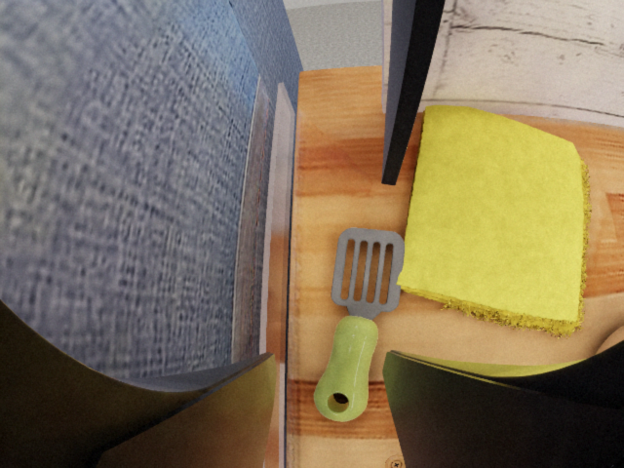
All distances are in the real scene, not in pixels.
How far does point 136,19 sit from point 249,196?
0.12 m

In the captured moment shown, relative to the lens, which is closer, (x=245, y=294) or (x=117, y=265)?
(x=117, y=265)

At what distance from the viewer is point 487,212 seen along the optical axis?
0.14 meters

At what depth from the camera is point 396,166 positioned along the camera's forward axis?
5.39 inches

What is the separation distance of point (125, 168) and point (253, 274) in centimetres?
11.5

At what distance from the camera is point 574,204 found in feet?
0.42

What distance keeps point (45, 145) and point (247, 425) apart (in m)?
0.08

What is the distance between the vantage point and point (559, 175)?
0.13 metres

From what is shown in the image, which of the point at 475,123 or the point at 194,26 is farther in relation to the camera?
the point at 475,123

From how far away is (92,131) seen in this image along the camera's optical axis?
6.4cm

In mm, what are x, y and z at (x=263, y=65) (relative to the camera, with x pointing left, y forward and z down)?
(35, 205, -122)

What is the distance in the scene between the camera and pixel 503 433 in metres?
0.03

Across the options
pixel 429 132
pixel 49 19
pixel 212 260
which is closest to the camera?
pixel 49 19

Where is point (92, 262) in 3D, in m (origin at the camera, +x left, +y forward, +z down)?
(0.055, 0.066, 0.007)

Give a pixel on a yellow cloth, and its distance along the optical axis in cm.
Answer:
(477, 168), 14.4 cm

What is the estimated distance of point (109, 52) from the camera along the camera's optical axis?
2.58 inches

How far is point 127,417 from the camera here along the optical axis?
0.02 meters

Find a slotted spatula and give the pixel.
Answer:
[346, 362]

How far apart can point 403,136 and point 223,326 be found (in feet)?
0.38
